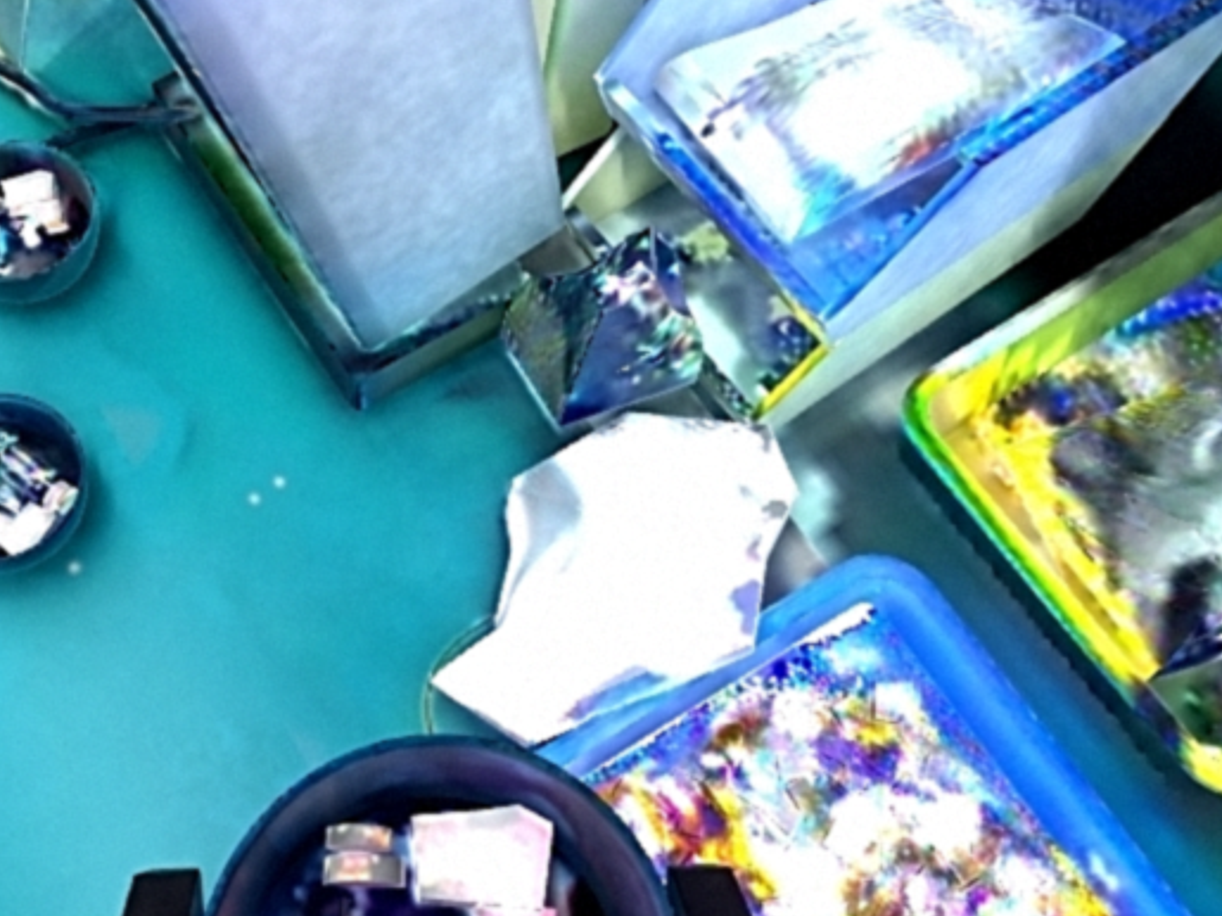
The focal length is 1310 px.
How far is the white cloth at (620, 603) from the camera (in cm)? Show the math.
True span ~ 9.0 cm
Edges: (558, 453), (657, 690)
Span in pixels = sqrt((657 - 558)**2 + (690 - 453)**2) = 257 px
Depth = focal length * true span / span in pixels = 1310 * 9.0 / 257 = 45.9 cm
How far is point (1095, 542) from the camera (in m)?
0.466
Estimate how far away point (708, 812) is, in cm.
42.0
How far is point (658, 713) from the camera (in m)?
0.424
